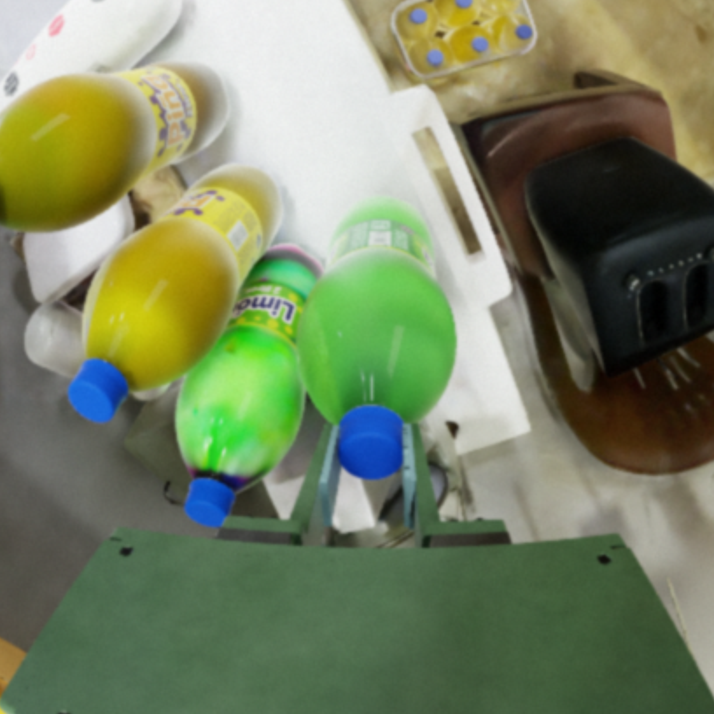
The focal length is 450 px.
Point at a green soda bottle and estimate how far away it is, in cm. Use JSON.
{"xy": [366, 326], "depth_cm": 22.1}
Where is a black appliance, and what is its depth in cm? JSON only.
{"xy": [618, 205], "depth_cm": 54.5}
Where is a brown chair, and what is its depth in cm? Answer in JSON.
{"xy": [672, 433], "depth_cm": 60.0}
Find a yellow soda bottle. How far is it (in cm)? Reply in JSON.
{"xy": [160, 107], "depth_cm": 25.2}
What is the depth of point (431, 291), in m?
0.25
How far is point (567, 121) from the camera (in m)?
0.68
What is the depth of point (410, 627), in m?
0.09
